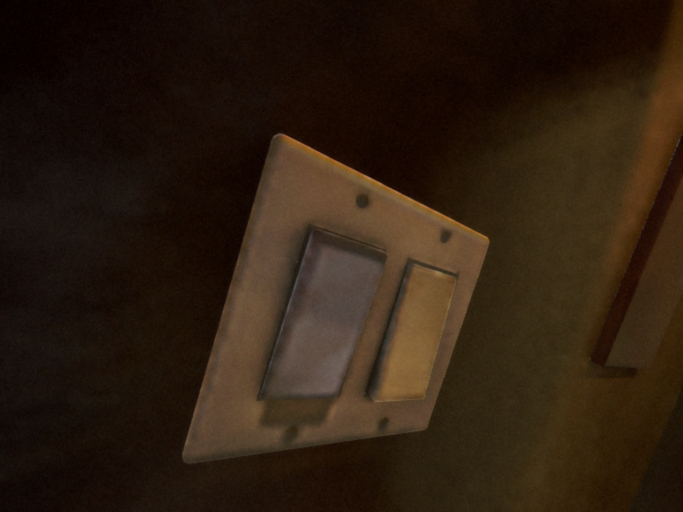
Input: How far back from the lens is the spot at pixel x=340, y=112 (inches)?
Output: Roughly 3 inches
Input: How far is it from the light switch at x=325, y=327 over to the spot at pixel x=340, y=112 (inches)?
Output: Roughly 3 inches
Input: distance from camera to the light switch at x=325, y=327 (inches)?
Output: Roughly 3 inches
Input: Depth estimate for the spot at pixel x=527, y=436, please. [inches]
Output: Roughly 8 inches
